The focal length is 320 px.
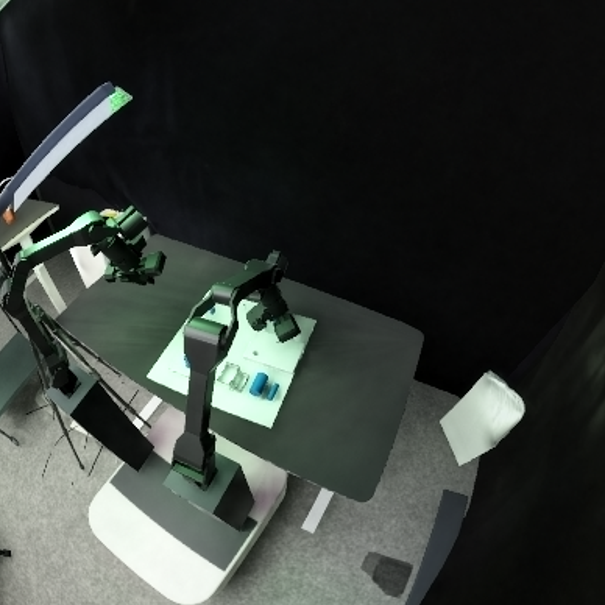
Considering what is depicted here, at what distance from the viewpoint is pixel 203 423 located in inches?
21.70

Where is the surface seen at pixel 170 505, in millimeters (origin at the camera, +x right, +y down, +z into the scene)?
(-522, 807, 1017)

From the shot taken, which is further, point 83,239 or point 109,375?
point 109,375

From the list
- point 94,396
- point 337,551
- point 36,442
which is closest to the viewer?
point 94,396

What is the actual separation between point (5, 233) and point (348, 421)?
2.141 metres

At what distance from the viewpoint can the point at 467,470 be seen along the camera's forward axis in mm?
1457

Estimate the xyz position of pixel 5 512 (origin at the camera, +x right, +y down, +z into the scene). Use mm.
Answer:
(-1701, 1175, 960)

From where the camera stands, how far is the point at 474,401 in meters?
1.420

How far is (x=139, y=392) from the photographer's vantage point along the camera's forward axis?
5.510 feet

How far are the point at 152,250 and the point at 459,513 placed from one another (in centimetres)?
195.6

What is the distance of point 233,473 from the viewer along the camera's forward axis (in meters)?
0.657

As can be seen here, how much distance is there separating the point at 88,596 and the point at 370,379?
1.693 m

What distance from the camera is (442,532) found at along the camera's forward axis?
1198 millimetres

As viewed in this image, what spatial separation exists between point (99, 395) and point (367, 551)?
1.336 metres

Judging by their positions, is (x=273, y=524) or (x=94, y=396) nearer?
(x=94, y=396)

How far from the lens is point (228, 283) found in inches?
22.93

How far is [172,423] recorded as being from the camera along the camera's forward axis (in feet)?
4.203
